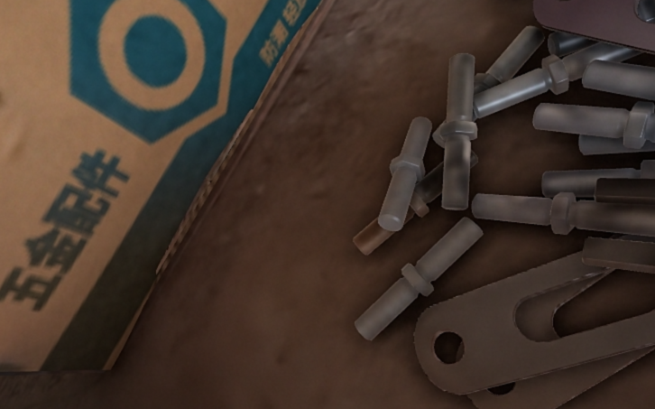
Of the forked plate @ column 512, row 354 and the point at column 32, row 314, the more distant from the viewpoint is the point at column 32, row 314.
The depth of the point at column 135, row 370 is 19 centimetres.
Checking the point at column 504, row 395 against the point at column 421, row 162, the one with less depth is the point at column 504, row 395.
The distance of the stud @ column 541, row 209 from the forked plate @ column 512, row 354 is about 4 centimetres.
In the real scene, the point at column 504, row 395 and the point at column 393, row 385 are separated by 3 centimetres, point to point.
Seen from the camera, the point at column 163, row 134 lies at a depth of 17 centimetres.
